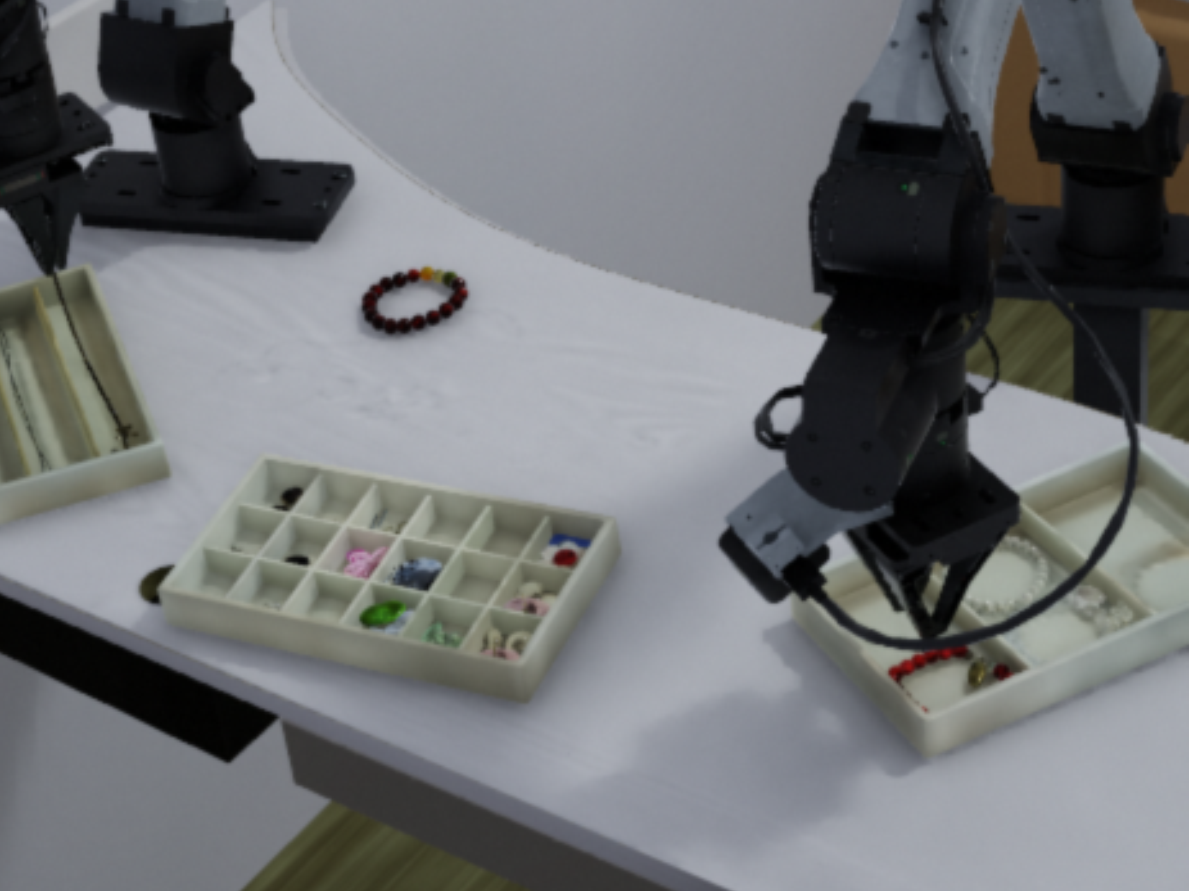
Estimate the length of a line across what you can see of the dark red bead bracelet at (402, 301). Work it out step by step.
Actual span ≈ 7.0 cm
Edge pixels: (362, 310), (467, 289)
Span in pixels = √((467 − 362)² + (310 − 289)²) = 107 px
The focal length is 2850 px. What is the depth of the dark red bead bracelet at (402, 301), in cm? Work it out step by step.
Depth = focal length × actual span ÷ span in pixels = 2850 × 7.0 ÷ 107 = 186.4 cm
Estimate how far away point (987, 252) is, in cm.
132.1
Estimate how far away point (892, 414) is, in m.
1.317
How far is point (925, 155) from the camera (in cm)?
135.7
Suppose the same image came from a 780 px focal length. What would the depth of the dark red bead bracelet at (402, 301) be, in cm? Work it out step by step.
Depth = focal length × actual span ÷ span in pixels = 780 × 7.0 ÷ 107 = 51.0 cm
